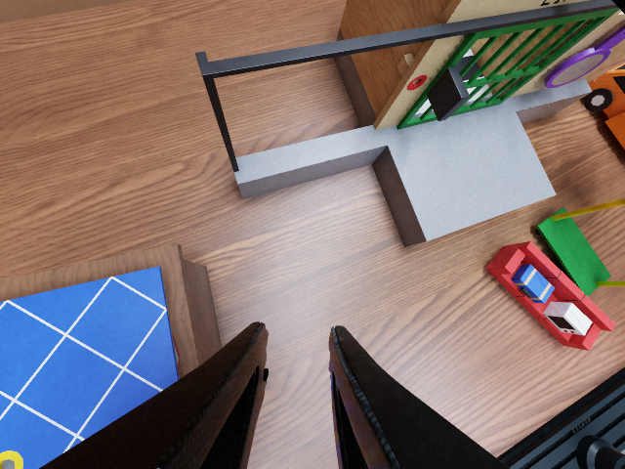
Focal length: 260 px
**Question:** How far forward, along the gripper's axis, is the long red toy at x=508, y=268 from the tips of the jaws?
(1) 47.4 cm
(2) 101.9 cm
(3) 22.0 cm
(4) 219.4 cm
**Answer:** 3

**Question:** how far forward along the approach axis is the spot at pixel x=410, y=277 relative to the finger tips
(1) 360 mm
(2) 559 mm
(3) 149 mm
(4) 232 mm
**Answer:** 4

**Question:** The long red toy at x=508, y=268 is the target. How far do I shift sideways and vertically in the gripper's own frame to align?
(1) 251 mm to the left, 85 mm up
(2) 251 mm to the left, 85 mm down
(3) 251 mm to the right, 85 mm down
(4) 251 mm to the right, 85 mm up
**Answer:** 3

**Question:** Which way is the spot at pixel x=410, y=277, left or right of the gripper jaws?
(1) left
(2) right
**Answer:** 2

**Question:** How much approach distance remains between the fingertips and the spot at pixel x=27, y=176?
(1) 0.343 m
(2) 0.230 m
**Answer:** 2

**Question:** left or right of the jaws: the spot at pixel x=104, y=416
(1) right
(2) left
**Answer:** 2

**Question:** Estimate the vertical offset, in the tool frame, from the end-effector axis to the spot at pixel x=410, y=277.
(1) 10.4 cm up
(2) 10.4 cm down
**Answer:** 2

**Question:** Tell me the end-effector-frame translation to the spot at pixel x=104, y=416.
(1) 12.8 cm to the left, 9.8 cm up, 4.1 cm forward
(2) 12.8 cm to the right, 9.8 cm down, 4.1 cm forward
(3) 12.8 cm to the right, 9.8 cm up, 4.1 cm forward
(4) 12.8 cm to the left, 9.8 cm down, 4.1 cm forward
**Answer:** 4

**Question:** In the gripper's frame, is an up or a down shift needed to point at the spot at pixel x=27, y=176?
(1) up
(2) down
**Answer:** 1

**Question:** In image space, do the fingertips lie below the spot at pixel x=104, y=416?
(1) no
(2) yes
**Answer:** 1

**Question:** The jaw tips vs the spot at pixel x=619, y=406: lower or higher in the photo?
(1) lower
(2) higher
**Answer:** 2

